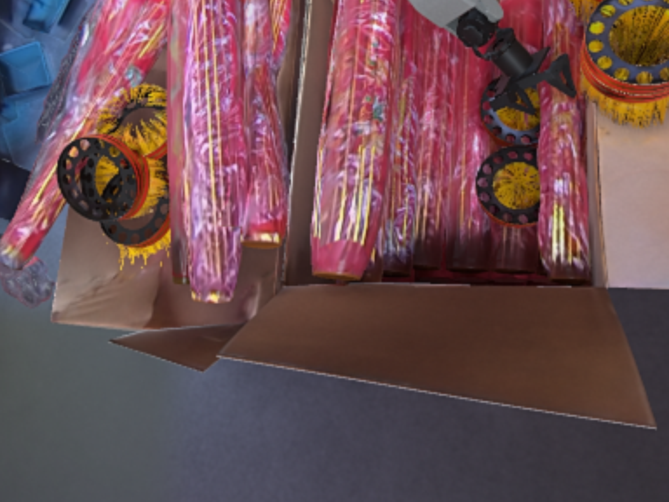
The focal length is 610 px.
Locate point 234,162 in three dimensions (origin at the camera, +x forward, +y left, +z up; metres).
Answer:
(1.073, 0.181, 0.158)

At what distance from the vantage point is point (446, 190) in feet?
4.237

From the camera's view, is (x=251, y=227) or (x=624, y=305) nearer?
(x=251, y=227)

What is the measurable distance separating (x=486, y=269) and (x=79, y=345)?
4.817ft

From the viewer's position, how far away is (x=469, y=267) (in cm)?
123.5

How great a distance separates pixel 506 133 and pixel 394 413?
872mm

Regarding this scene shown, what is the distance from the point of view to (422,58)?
1.296 metres

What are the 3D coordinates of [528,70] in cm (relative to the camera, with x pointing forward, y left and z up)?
(112.5, -35.1, 32.9)

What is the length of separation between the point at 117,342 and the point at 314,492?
929mm

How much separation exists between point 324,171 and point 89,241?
54.3 cm

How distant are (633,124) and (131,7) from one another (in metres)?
0.914

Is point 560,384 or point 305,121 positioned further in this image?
point 305,121

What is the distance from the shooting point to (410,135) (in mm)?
1253

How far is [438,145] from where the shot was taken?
129.6cm

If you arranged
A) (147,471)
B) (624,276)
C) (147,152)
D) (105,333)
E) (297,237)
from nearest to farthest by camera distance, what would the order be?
(624,276), (147,152), (297,237), (147,471), (105,333)

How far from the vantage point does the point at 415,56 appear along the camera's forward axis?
1.275 meters

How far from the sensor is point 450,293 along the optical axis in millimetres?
1033

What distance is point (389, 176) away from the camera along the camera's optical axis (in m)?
1.183

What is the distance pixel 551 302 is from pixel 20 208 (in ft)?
3.353

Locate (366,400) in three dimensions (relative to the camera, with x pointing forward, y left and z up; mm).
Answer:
(1782, -89, -428)

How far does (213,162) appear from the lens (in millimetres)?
1062

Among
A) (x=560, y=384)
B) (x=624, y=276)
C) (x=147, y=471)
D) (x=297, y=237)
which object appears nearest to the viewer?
(x=560, y=384)

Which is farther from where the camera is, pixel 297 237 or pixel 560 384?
pixel 297 237
